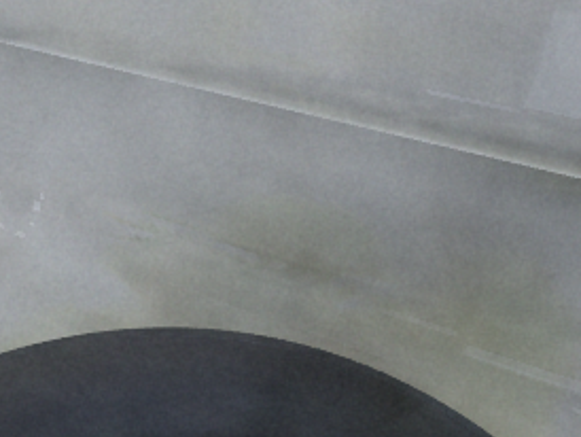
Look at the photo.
Distance of point (87, 211) from the lens in cm? Answer: 35.6
If you measured from the camera, would point (87, 361) or point (556, 213) be closer? Answer: point (87, 361)
Tell me: point (51, 361) or point (579, 228), which is nearer the camera? Answer: point (51, 361)
what is distance of point (81, 5) to the camera
(in cm) Answer: 23.8
What's the depth to point (372, 397) in cm? Answer: 21.8
I'm wondering how far point (51, 361) is from point (87, 361). (in cm) Answer: 0.9
